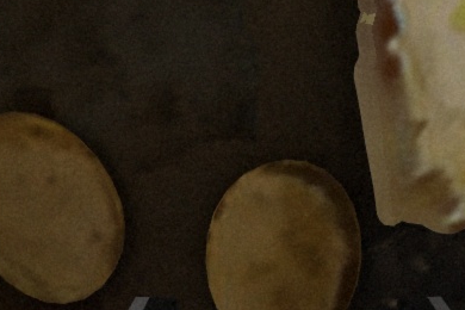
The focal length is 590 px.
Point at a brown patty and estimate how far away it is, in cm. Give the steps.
Pixel: (261, 280)
Endpoints: (206, 248), (360, 248)
Size in the image = 360 − 206 = 154 px
True size ≈ 7.0 cm
Depth = focal length × true size ÷ size in the image = 590 × 7.0 ÷ 154 = 26.8 cm
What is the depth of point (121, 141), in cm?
25.8
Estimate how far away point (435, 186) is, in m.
0.23
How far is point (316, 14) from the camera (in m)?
0.24
